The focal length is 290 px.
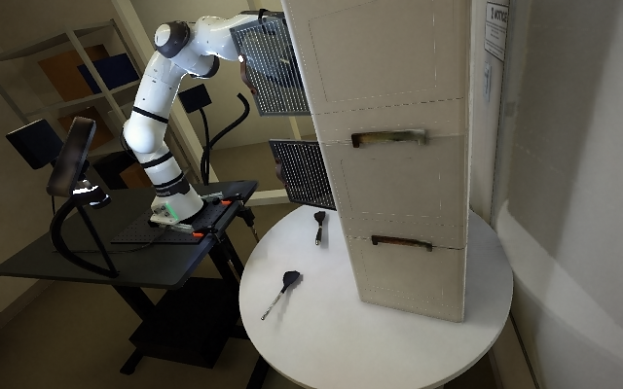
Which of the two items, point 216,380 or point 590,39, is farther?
point 216,380

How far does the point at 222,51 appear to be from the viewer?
869mm

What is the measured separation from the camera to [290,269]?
109.1 cm

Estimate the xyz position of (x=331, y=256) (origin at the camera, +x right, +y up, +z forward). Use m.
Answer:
(0.074, -0.230, 1.096)

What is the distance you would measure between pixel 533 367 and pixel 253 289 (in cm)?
84.4

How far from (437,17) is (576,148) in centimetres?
31.8

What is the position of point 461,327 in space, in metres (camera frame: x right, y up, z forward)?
(0.389, -0.344, 0.764)

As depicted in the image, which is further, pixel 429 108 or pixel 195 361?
pixel 195 361

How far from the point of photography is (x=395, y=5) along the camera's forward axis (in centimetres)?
42.9

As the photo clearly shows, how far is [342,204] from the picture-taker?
70.0 cm

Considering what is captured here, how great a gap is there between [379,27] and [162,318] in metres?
1.797

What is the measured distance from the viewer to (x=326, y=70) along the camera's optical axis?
52.8 centimetres

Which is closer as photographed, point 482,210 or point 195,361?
point 482,210

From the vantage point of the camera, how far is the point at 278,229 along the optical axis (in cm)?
132.1

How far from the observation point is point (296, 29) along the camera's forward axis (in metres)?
0.508

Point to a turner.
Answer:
[287,277]

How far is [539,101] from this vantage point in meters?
0.597

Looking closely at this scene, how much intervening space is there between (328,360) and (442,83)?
0.709 meters
